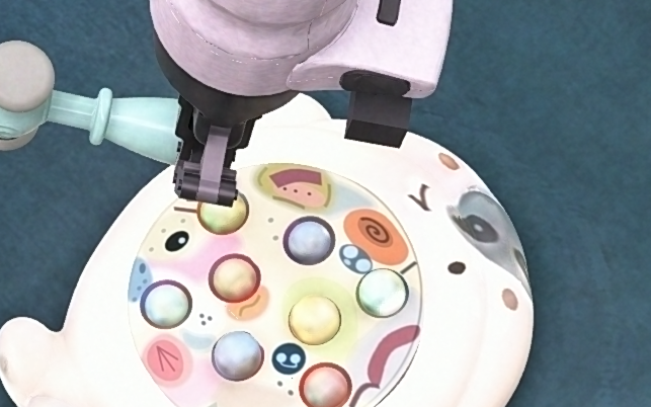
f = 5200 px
The range from the camera to the green toy hammer at pixel (148, 131) is 2.43 m.
The camera's distance to the white animal toy at pixel (315, 391) comes out to 2.49 m.
The segment joining the spot at pixel (451, 341) and the green toy hammer at pixel (148, 131) has a length of 0.19 m.
The spot at pixel (295, 60) appears at a camera distance of 2.23 m.
The z-distance from the camera to the spot at pixel (328, 7) is 2.18 m.
The spot at pixel (318, 95) and the white animal toy at pixel (315, 391) sit about 0.18 m from each other.
The range from the camera to the spot at pixel (451, 341) is 2.50 m.
